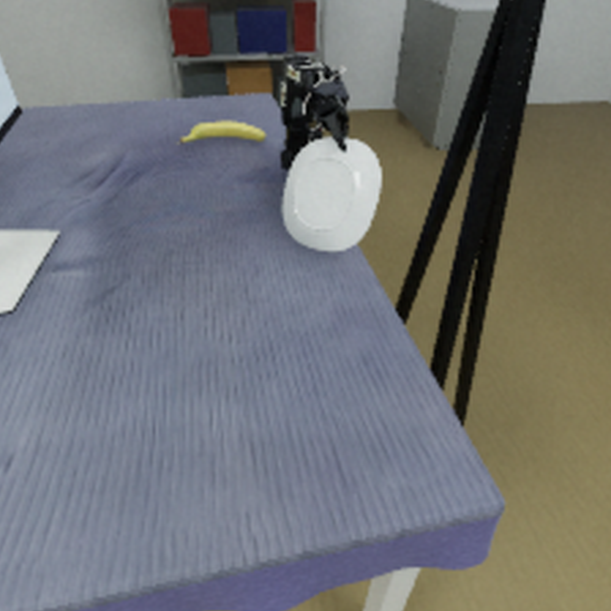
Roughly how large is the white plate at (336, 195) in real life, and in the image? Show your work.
Actual size ≈ 18.3 cm
Edges: (325, 250), (337, 144)
Apparent size = √((337 - 325)² + (250 - 144)²) = 107 px
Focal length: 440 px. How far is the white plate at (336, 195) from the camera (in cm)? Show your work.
Distance from the camera = focal length × actual size / apparent size = 440 × 18.3 / 107 = 75.3 cm
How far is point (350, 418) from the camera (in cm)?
52.8
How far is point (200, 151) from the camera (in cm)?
115.8
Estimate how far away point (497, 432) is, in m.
1.322
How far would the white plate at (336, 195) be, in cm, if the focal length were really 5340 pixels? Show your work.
Distance from the camera = focal length × actual size / apparent size = 5340 × 18.3 / 107 = 913.3 cm
